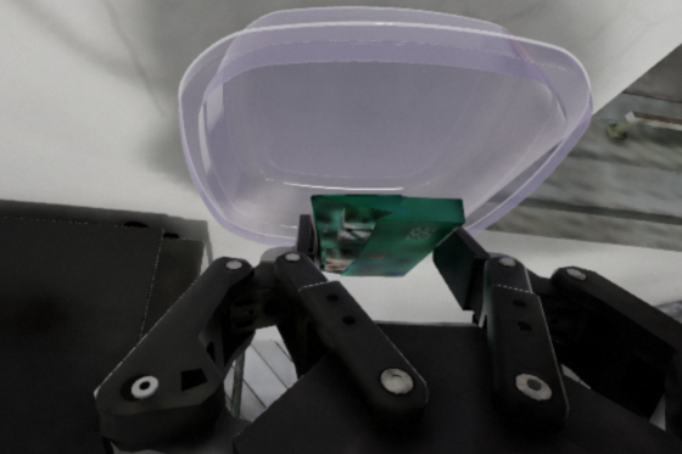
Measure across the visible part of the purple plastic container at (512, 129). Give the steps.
Physical span ≈ 15.8 cm
Edges: (180, 134), (592, 109)
Span in pixels = √((592 − 180)² + (134 − 109)²) = 413 px
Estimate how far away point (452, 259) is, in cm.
14.7
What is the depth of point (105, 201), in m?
0.306
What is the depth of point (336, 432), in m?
0.067
